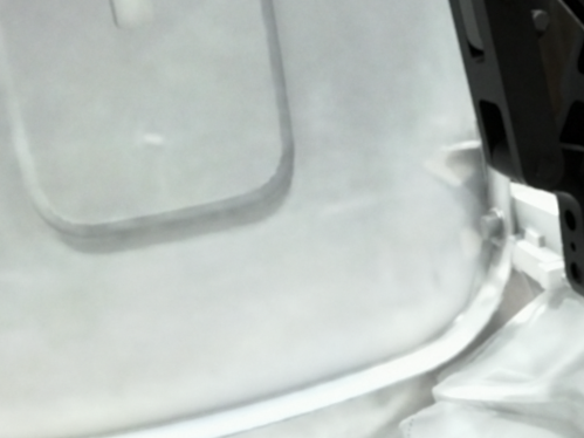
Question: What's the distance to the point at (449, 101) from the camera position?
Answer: The depth is 34.0 cm.

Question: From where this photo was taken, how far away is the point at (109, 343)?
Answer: About 33.3 cm from the camera.

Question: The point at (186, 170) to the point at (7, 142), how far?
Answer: My estimate is 6.7 cm.

